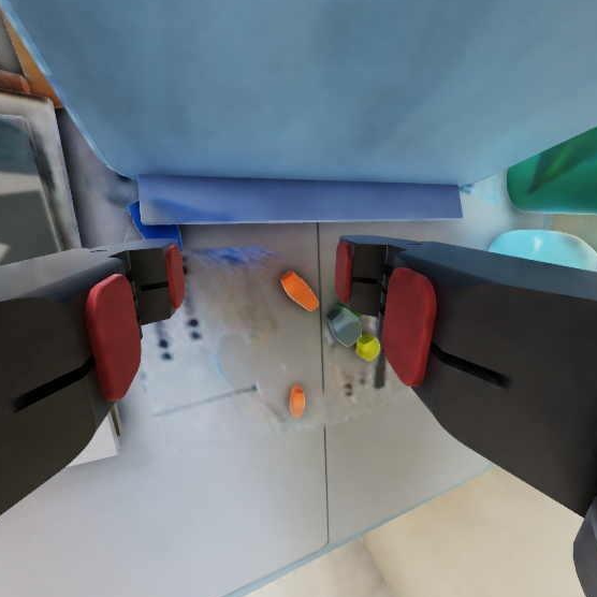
Operator: Tell me whether the point at column 118, row 111 is closer to the camera than the grey toy near column 338, row 318. Return a boolean.
Robot: true
Operator: Tell me whether the point at column 258, row 140 is closer to the camera than the orange toy near column 302, row 292. Return a boolean.
Robot: true
Operator: Tell me whether the point at column 442, row 43 is closer to the camera than the point at column 420, row 212. Return a boolean.
Robot: true
Operator: Tell me whether the point at column 233, row 22 is closer to the camera than the point at column 348, row 552. Return a boolean.
Robot: true
